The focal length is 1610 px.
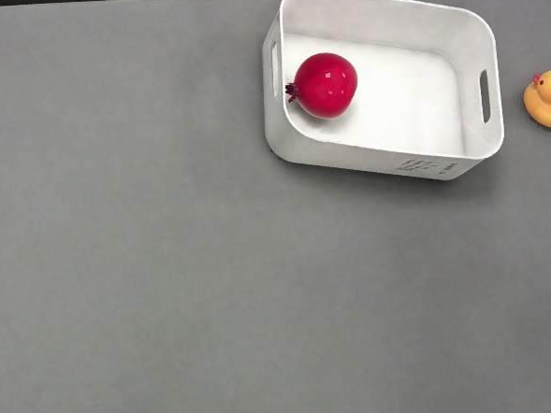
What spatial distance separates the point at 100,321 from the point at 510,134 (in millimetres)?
599

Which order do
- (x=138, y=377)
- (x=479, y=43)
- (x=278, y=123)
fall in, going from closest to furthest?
(x=138, y=377) → (x=278, y=123) → (x=479, y=43)

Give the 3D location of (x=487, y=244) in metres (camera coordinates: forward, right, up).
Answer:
(1.939, 0.256, -0.046)

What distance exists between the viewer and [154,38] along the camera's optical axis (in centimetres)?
190.2

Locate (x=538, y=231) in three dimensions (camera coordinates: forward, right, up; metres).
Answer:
(1.971, 0.322, -0.030)

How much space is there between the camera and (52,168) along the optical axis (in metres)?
1.79

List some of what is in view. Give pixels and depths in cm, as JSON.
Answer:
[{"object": "red pomegranate", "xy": [334, 86], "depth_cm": 186.9}]

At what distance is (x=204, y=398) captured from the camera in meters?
1.74

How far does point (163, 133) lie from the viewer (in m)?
1.85

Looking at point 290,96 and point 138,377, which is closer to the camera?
point 138,377

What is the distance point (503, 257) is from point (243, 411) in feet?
1.31

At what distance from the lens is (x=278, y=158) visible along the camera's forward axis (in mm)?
1891

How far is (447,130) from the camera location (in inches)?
78.10

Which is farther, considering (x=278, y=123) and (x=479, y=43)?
(x=479, y=43)

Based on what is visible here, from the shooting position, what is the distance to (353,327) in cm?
183.4

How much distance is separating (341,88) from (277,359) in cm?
32.8

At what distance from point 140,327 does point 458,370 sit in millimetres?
379

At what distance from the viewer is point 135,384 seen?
1.72 metres
